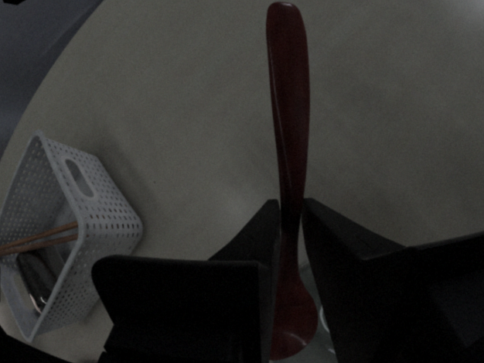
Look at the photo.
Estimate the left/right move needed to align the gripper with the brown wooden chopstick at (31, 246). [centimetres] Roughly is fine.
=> Just about 28 cm to the left.
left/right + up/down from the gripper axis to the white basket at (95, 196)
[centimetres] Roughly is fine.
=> Shift 16 cm to the left and 5 cm down.
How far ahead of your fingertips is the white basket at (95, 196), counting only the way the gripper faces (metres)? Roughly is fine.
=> Something like 0.11 m.
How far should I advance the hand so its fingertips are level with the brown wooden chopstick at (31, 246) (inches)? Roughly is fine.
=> That'd be 4 in.
